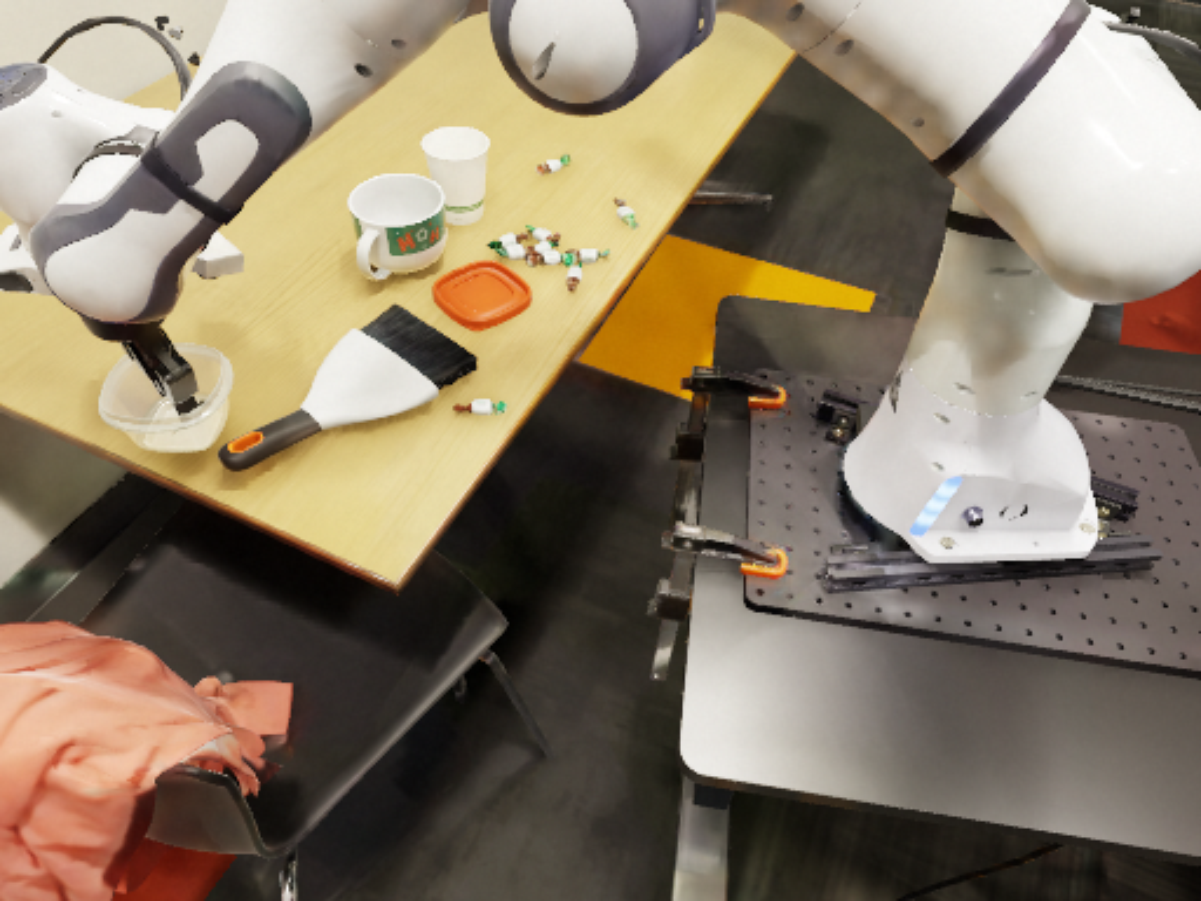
Prompt: Depth reading at the white mug at pixel (383, 214)? Roughly is fine. Reply in plain English.
Response: The white mug at pixel (383, 214) sits about 45 inches away.

Prompt: Please work out how wide the white mug at pixel (383, 214) is. Roughly is fine. Reply in plain English.
Response: Around 4 inches, I'd say.

